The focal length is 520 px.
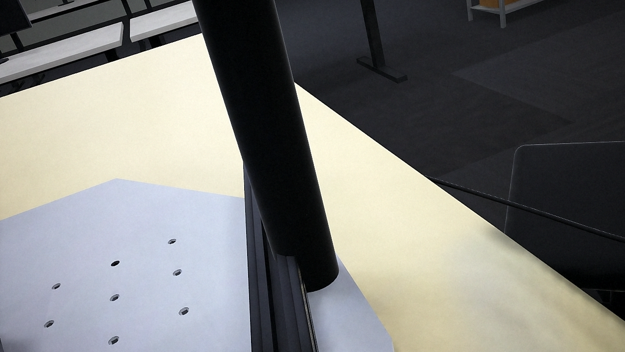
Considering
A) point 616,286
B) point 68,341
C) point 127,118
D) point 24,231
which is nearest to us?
point 68,341

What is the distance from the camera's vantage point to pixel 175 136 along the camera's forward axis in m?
0.580

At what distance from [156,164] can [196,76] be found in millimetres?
309

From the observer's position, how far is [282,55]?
22.3cm

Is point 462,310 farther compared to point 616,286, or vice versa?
point 616,286

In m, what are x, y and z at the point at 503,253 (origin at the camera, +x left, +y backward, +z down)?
(-0.106, -0.286, 0.043)

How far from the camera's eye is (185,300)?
300mm

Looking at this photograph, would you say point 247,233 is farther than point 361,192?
No

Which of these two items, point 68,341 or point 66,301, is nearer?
point 68,341

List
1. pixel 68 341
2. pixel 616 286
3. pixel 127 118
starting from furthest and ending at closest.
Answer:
pixel 616 286 > pixel 127 118 > pixel 68 341

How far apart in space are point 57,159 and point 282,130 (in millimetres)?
475

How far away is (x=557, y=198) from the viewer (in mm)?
1048

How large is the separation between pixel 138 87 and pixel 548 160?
894mm

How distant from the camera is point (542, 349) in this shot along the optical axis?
0.226m

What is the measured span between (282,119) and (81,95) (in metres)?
0.747

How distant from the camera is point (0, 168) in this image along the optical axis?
63.3 cm

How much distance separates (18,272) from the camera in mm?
376

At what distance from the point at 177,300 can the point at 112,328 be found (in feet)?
0.126

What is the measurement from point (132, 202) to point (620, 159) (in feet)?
3.479

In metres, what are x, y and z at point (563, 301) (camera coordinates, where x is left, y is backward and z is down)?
(-0.120, -0.246, 0.060)

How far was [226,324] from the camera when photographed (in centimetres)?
27.3

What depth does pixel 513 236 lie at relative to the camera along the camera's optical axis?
0.983 meters

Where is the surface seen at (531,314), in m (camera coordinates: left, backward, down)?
(-0.104, -0.244, 0.065)
